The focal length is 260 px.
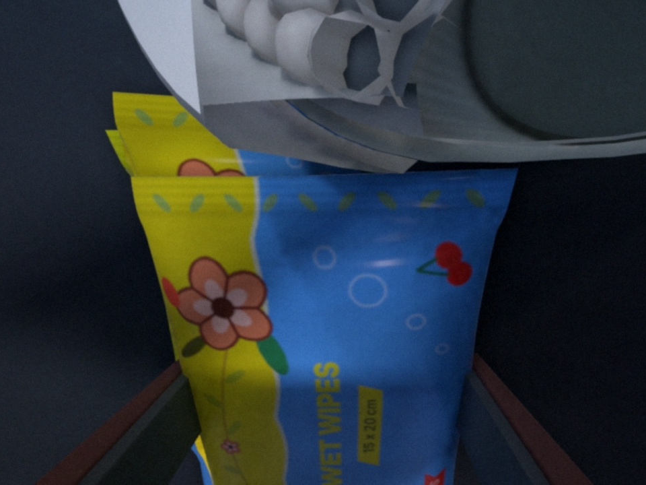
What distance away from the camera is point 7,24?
8.4 centimetres

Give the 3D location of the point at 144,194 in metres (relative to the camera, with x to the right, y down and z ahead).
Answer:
(-0.041, -0.012, 0.069)

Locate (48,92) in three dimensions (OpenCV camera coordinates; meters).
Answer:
(-0.082, -0.046, 0.092)

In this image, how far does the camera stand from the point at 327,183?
6.1cm

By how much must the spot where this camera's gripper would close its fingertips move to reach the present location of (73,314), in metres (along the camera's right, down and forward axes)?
(-0.094, -0.015, 0.017)

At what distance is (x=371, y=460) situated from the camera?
0.252 feet

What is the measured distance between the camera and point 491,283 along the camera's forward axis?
3.04 inches

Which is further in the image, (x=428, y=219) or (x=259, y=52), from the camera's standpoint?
(x=428, y=219)

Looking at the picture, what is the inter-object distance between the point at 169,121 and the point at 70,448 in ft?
0.436

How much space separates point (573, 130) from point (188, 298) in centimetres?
9.9

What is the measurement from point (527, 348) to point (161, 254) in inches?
4.10

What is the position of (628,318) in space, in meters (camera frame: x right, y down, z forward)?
(0.074, 0.018, 0.054)

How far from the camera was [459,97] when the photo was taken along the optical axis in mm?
59

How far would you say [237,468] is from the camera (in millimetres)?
82

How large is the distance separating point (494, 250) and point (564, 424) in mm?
55

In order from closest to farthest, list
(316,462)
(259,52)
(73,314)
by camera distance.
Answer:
(259,52), (316,462), (73,314)

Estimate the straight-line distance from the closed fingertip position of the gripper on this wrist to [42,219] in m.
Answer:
0.106

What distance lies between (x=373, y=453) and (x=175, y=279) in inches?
2.89

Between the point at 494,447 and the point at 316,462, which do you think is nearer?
the point at 494,447

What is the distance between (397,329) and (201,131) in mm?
79

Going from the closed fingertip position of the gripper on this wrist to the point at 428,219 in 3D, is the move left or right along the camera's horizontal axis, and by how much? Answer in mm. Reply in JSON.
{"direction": "right", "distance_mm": 19}

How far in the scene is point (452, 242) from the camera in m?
0.054

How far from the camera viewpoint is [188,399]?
0.244 ft

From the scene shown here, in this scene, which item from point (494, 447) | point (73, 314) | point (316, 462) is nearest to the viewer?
point (494, 447)

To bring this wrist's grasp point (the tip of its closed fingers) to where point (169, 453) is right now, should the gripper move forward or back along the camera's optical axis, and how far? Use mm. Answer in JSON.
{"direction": "back", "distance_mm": 24}

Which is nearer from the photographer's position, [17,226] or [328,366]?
[328,366]

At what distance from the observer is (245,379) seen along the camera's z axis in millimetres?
70
